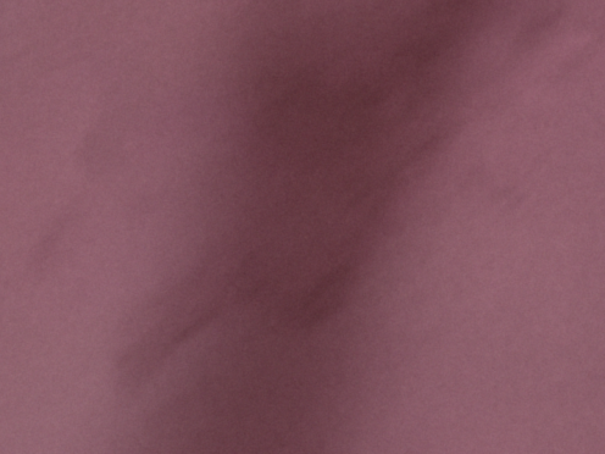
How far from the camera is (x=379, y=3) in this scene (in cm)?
78.9

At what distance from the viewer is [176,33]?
2.717ft

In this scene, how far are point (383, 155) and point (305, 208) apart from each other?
0.070 ft

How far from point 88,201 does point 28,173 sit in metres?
0.02

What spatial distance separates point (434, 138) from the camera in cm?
75.3

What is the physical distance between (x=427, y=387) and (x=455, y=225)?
38mm

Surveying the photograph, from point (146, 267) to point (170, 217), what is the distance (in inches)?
0.51

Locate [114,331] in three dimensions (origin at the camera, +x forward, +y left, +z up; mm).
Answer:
(787, 42, -23)

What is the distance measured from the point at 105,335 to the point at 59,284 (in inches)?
1.02

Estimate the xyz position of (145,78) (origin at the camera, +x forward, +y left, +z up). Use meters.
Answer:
(0.827, 0.036, 0.034)

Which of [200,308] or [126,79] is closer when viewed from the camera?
[200,308]

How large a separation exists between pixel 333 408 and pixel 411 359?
0.02 m

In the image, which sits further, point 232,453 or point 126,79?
point 126,79

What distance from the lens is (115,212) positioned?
2.657 feet

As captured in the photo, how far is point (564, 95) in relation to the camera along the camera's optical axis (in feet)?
2.41

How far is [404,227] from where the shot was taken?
74.5cm

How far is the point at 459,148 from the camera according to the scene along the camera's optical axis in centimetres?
74.6

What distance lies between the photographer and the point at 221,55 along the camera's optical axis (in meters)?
0.81

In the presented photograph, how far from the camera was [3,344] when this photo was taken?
809 mm

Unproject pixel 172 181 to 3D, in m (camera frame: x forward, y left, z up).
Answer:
(0.803, 0.029, 0.010)
